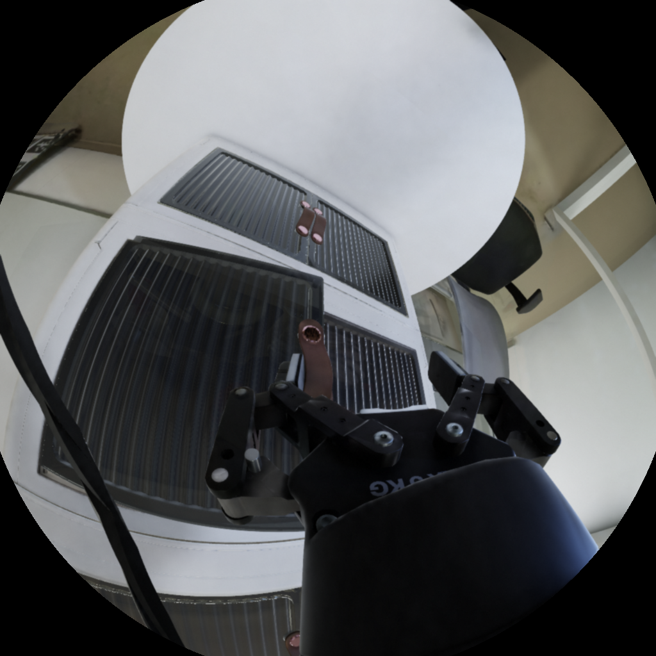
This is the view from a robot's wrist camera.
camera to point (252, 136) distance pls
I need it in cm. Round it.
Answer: Roughly 33 cm.
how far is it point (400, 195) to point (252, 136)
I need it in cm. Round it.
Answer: Roughly 32 cm.
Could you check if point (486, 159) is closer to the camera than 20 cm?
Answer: No.
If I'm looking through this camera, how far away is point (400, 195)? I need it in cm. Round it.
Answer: Roughly 44 cm.
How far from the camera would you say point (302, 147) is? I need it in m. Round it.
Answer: Roughly 0.36 m.
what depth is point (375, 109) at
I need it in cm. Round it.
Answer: Roughly 29 cm.
